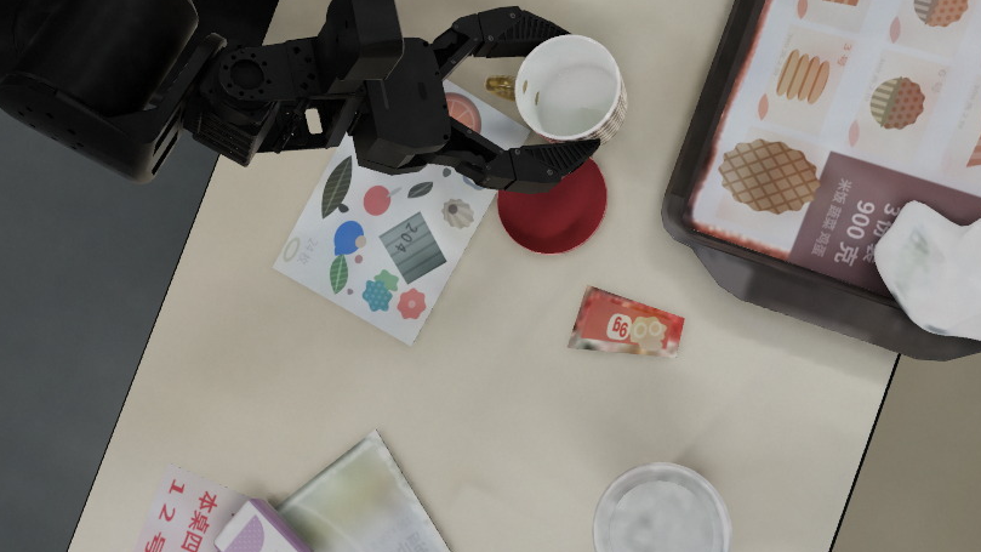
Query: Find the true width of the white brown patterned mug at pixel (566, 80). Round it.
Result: 9 cm
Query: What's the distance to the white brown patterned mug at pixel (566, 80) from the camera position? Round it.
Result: 83 cm
